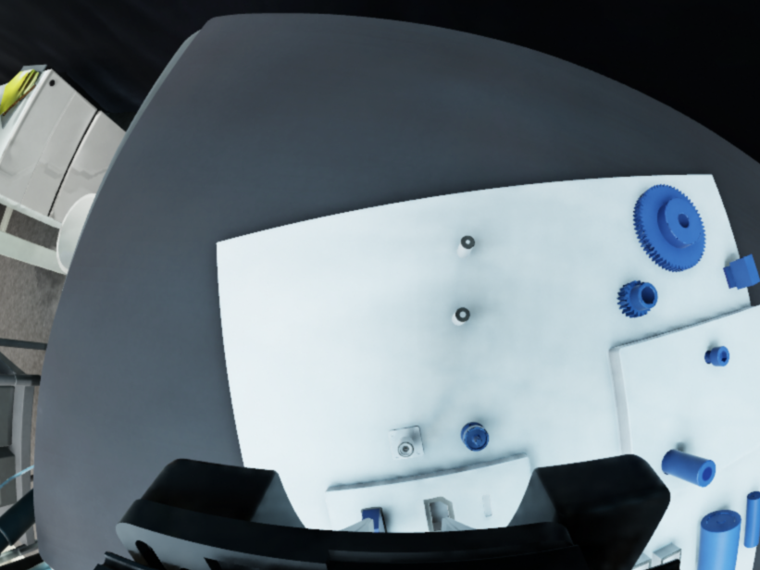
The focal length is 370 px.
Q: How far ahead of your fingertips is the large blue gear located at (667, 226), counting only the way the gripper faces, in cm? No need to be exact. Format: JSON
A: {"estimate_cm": 9}
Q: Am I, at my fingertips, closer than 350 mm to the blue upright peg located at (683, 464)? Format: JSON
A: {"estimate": true}
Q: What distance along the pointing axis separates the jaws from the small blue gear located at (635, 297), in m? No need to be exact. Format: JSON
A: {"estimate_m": 0.08}
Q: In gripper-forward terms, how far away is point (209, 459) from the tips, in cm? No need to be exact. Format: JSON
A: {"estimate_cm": 6}
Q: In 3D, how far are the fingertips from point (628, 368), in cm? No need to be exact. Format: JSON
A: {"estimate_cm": 15}
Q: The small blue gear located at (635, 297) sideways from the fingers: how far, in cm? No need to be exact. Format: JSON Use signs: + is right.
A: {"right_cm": 13}
